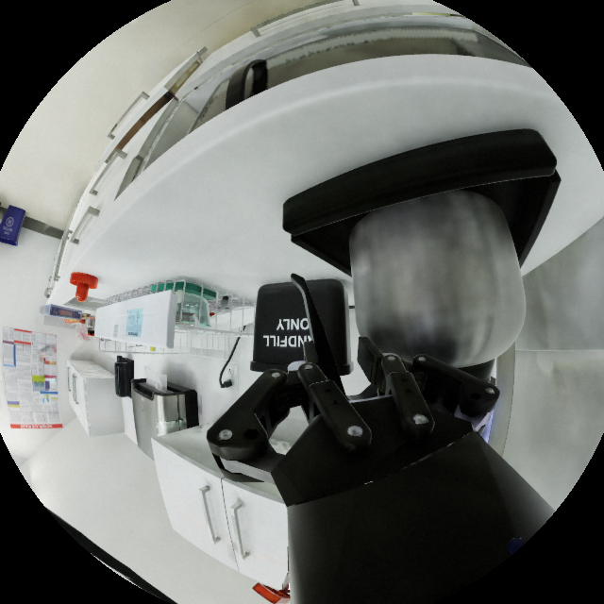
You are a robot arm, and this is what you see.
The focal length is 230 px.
Measured point to point, the white dish rack at (x=150, y=322) and the cabinet door at (x=186, y=482) are 514 mm apart.
The depth at the point at (x=178, y=447) is 539 mm.
The point at (x=384, y=85) lies at roughly 67 mm from the camera.
The range from the camera to the red disc at (x=90, y=280) is 331 mm.
From the lens, the white dish rack at (x=150, y=322) is about 353 mm away.
Relative to the camera, the cabinet door at (x=186, y=482) sits at a depth of 459 mm.
